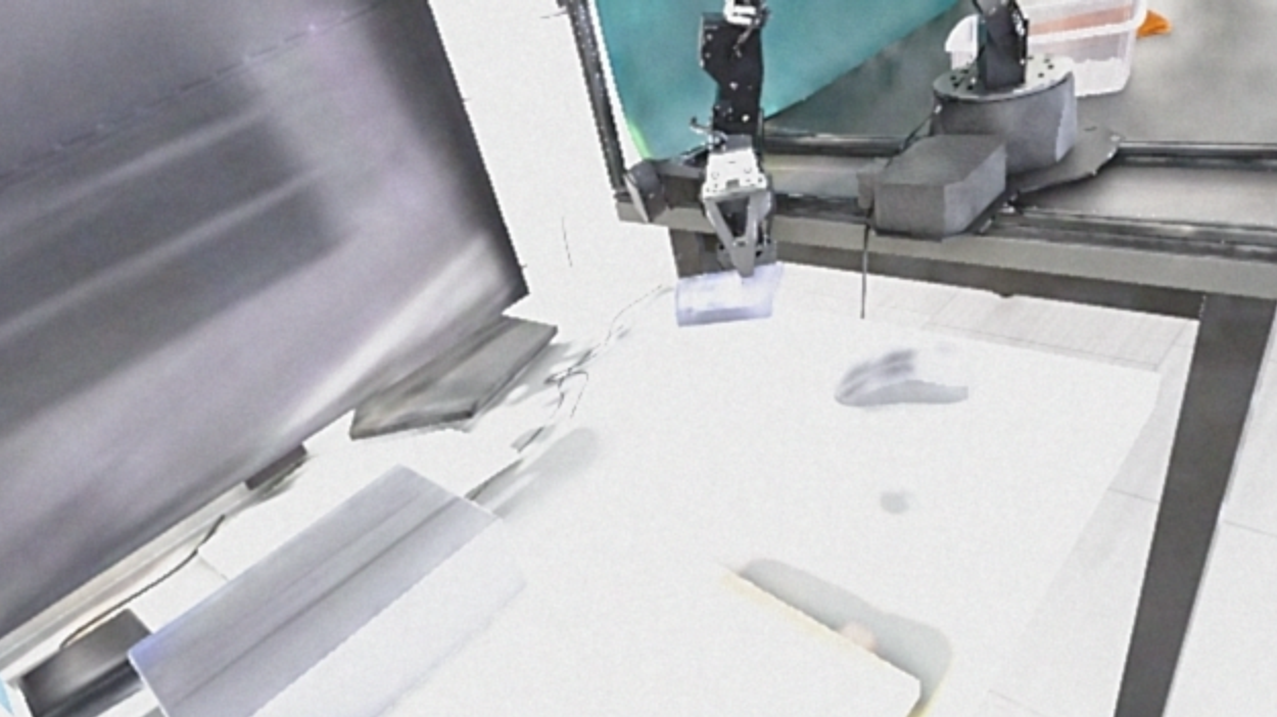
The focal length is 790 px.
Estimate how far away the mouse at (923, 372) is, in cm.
54.7
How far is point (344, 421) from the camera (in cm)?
75.5
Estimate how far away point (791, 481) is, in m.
0.54
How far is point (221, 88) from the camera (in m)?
0.58
